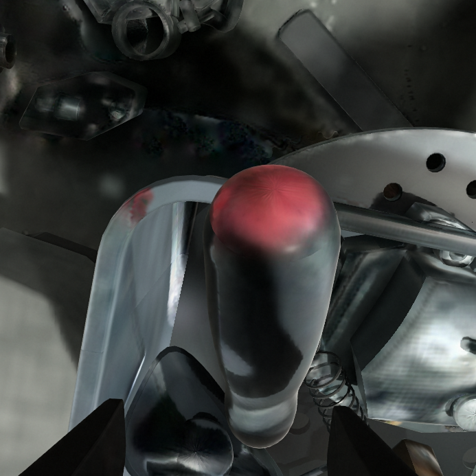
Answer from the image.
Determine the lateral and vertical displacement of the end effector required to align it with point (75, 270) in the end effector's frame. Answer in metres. left 0.104 m / down 0.091 m
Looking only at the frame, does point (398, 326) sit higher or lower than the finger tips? higher
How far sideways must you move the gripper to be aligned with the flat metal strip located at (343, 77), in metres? right 0.076 m
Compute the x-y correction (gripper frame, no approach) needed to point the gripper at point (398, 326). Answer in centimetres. right 4.7 cm / down 1.1 cm
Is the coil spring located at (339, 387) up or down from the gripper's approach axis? down
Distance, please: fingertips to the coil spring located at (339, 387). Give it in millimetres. 80 mm
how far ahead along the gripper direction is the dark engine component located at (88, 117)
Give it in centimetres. 28.8 cm
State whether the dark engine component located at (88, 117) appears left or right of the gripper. left
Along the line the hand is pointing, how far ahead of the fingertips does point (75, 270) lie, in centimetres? 23.5 cm
